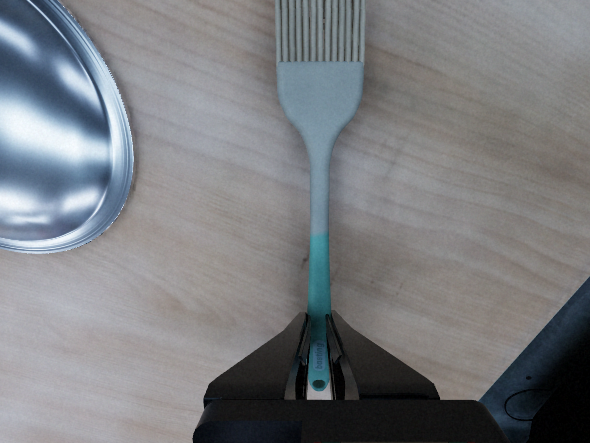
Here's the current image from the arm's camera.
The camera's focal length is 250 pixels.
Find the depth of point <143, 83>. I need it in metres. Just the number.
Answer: 0.127
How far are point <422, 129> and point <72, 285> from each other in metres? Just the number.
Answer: 0.230
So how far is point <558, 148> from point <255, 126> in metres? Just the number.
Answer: 0.155
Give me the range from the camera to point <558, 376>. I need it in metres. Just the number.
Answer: 0.914
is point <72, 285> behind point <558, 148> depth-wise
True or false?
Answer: true
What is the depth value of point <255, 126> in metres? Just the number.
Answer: 0.128
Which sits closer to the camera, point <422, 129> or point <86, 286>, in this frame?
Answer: point <422, 129>
